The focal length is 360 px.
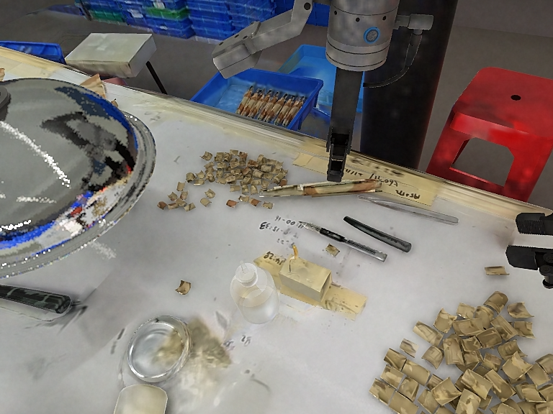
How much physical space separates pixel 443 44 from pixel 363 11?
34.3cm

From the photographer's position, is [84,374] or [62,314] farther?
[62,314]

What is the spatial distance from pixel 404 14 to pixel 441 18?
0.056m

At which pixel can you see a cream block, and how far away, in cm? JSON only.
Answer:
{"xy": [304, 272], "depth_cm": 40.5}

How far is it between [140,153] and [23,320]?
27.2cm

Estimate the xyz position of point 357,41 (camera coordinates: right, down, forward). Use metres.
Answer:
(0.068, -0.140, 0.302)

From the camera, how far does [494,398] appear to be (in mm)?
331

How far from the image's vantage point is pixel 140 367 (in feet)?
1.283

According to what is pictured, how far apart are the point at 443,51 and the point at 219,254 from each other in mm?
468

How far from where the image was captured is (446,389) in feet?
1.100

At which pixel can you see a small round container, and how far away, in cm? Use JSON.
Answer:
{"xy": [149, 346], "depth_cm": 40.4}

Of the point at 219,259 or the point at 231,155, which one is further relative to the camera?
the point at 231,155

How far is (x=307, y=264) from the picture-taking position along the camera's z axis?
41.1cm

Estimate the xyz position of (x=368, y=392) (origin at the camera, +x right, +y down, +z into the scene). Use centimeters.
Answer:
(8.9, 18.1, 34.8)

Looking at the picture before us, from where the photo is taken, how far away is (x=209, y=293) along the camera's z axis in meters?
0.439

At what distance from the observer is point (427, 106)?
0.637 m

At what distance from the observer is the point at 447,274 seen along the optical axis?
0.412 m

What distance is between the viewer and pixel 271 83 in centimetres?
119.9

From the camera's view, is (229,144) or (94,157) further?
(229,144)
